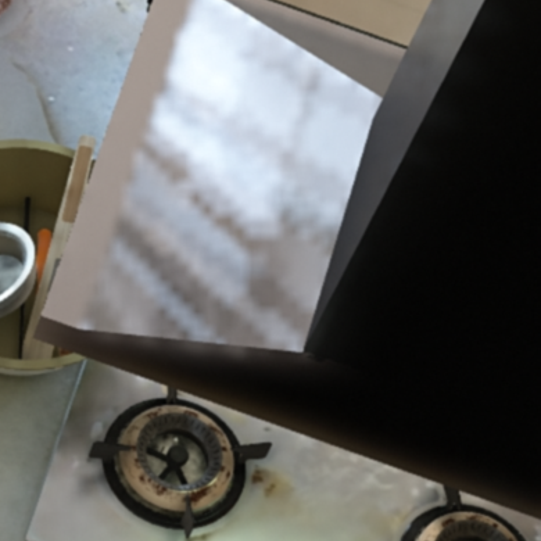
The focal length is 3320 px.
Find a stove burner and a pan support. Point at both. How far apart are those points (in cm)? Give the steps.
Stove burner: at (136, 457), depth ≈ 431.1 cm
Pan support: at (239, 455), depth ≈ 437.5 cm
Difference across the image ≈ 13.8 cm
Depth difference = 437.5 - 431.1 = 6.4 cm
Straight-line distance = sqrt(difference across the image^2 + depth difference^2) = sqrt(13.8^2 + 6.4^2) = 15.2 cm
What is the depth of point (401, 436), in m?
3.61
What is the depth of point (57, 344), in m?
3.66
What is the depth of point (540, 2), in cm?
295.1
